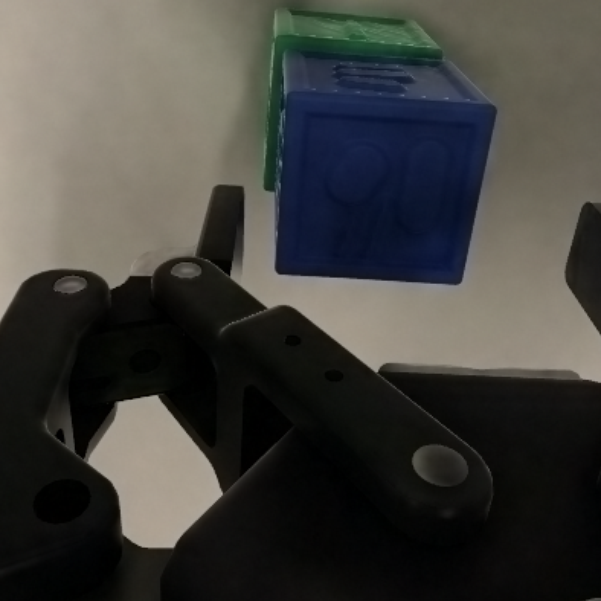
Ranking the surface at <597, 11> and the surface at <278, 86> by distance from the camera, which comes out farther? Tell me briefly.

The farther one is the surface at <597, 11>.

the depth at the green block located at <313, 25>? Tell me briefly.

That's 0.240m.

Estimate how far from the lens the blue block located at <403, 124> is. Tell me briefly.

It's roughly 0.176m from the lens.

